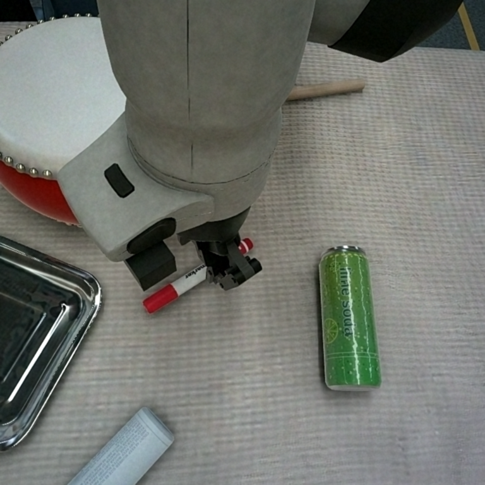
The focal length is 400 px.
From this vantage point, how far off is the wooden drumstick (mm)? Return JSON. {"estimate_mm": 600}
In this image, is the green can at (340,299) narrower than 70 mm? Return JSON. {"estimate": true}
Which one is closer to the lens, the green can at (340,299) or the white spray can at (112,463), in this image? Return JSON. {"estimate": "white spray can"}
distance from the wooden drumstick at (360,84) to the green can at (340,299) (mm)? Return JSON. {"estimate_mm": 355}
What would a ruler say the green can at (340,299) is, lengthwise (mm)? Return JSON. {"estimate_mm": 151}
